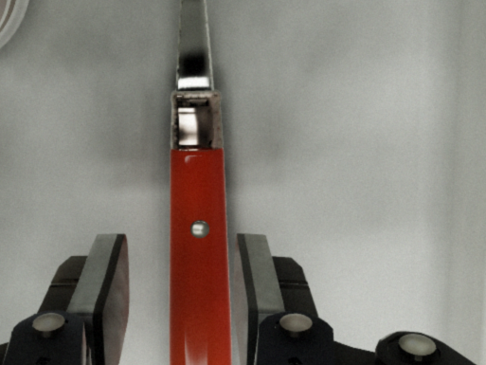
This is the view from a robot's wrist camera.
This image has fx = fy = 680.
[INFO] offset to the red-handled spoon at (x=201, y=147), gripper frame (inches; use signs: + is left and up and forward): (-0.2, 1.0, 0.7)
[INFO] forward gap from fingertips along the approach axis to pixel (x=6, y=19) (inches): 0.7
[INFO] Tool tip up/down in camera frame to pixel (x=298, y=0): up
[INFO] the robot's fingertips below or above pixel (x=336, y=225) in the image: below
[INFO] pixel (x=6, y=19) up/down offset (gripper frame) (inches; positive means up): 2.2
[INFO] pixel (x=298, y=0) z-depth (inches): 6.6
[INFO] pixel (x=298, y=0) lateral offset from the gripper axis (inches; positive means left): -1.1
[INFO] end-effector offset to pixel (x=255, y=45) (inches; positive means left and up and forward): (-0.7, 1.9, 1.1)
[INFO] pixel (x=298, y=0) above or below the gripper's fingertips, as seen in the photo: above
